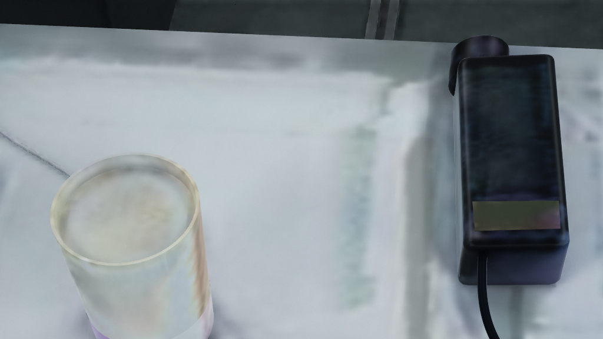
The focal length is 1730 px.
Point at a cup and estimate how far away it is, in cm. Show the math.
Position in the image: (159, 261)
Opposite edges: (63, 258), (204, 240)
Size in the image = sqrt((204 - 63)**2 + (258 - 240)**2) = 142 px
Actual size ~ 5.5 cm
Depth = focal length * actual size / size in the image = 1730 * 5.5 / 142 = 67.0 cm
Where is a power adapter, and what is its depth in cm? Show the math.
Position in the image: (499, 134)
Opposite edges: (454, 163), (562, 157)
Size in the image = sqrt((562 - 454)**2 + (163 - 157)**2) = 108 px
Actual size ~ 4.9 cm
Depth = focal length * actual size / size in the image = 1730 * 4.9 / 108 = 78.5 cm
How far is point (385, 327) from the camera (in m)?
0.72
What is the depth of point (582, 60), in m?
0.81
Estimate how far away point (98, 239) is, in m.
0.67
